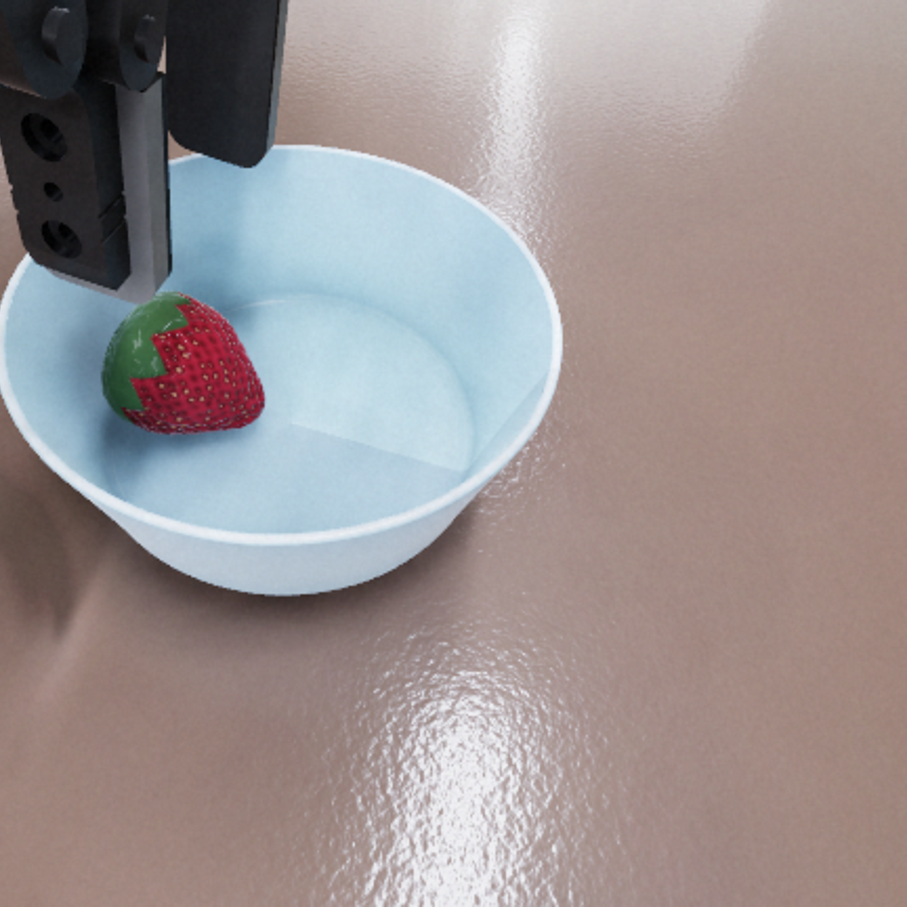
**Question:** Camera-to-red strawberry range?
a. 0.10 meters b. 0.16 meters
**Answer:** b

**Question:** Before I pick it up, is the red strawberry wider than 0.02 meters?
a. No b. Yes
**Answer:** b

